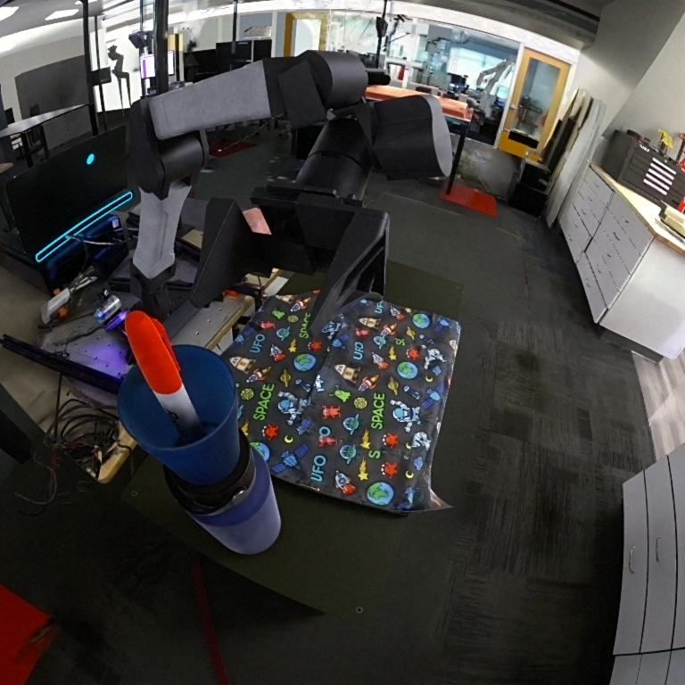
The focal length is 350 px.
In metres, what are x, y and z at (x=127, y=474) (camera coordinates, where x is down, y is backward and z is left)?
(0.516, -1.114, 0.836)

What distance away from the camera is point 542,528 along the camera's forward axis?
111.1 centimetres

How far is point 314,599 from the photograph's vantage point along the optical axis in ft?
1.171

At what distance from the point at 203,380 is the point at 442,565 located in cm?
118.6

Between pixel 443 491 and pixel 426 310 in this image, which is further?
pixel 443 491

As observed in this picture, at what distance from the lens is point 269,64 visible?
219 mm

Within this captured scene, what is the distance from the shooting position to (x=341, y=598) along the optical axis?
1.183ft

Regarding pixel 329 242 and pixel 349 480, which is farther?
pixel 349 480

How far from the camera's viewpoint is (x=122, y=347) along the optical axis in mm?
611

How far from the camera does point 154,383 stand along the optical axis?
170mm

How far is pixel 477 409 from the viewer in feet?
4.901

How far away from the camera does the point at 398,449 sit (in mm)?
515

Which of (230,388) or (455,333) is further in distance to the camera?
(455,333)

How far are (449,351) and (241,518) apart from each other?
0.524 m

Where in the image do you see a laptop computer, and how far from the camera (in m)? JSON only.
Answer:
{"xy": [50, 210], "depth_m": 0.641}

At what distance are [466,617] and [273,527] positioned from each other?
1.037 meters

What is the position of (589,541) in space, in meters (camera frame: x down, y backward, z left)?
(0.850, -1.053, -1.052)

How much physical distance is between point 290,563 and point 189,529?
0.475ft
